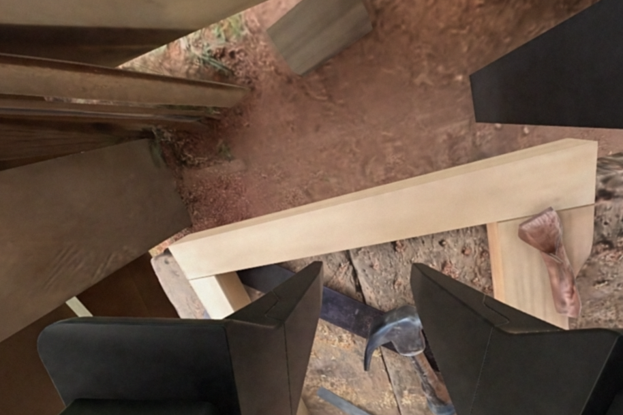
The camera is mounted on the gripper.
- the reddish-brown bark chip at 549,239 from gripper fingertips (centimeters): 16.0
- pre-approach end effector alignment for the dark flat metal strip at 342,317 (centimeters; count right and down as positive): -1.2, +15.3
- the dark flat metal strip at 342,317 approach depth from the jaw tips (centimeters): 15.7
